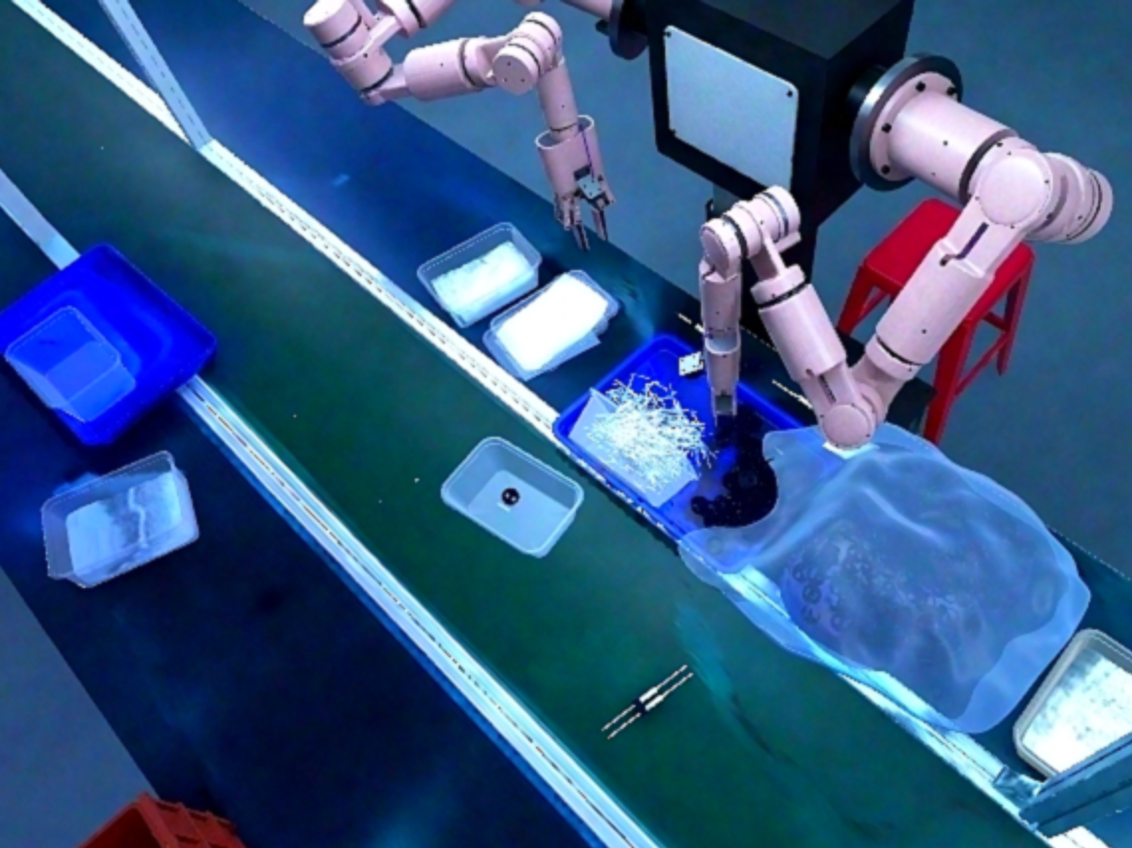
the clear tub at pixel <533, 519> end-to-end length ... 0.182 meters
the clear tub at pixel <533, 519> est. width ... 0.129 meters
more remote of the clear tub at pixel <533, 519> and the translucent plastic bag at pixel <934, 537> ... the clear tub
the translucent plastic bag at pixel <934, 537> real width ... 0.415 meters
